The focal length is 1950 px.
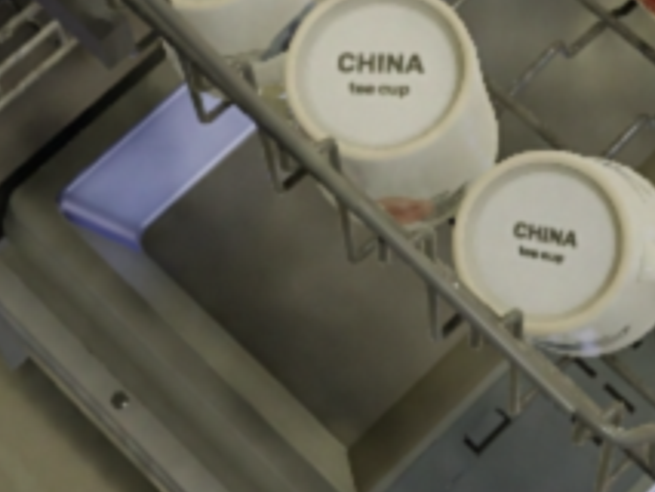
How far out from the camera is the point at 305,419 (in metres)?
0.963

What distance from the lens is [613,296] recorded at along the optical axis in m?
0.544

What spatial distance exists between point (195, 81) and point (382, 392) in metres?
0.459

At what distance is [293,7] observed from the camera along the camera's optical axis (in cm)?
60.5

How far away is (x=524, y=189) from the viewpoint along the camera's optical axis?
557 mm

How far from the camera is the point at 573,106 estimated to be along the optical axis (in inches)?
40.25

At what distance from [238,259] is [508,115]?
0.162 metres

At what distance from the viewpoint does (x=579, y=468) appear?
36.64 inches

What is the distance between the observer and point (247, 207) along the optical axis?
1011 millimetres

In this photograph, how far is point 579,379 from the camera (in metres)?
0.948

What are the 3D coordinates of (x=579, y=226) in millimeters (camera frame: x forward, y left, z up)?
(552, -72, 6)

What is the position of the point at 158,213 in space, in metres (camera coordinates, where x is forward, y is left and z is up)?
(1.012, 0.088, 0.017)

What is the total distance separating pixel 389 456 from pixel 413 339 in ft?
0.220

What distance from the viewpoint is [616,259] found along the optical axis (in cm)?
54.7

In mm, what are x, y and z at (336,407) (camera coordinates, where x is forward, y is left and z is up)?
(968, -5, -80)
